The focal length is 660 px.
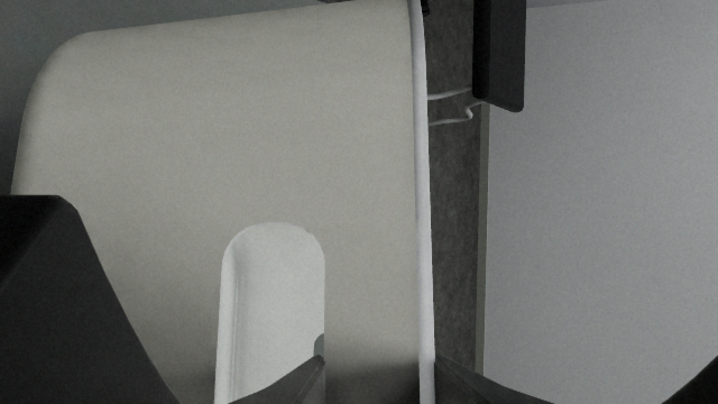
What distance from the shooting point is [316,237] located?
131mm

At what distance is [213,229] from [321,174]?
24 millimetres

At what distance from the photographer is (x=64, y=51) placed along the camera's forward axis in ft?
0.502

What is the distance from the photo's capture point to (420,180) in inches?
5.21

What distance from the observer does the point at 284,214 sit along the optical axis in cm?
13.3

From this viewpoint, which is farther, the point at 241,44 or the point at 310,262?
the point at 310,262

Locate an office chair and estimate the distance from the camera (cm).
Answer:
(497, 76), 194.9 cm

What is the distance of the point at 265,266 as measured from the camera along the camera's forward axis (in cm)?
40.4

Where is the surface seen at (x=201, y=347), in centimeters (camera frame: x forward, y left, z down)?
(12.6, 3.0, 2.8)

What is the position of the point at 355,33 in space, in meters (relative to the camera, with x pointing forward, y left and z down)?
(0.147, 0.001, -0.037)

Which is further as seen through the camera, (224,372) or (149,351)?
(224,372)

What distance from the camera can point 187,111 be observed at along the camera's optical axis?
0.460 feet

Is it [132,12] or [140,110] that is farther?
[132,12]

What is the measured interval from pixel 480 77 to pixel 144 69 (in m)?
1.794

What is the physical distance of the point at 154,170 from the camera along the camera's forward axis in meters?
0.137

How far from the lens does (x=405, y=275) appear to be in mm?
128

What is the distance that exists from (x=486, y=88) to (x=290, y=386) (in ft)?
6.049
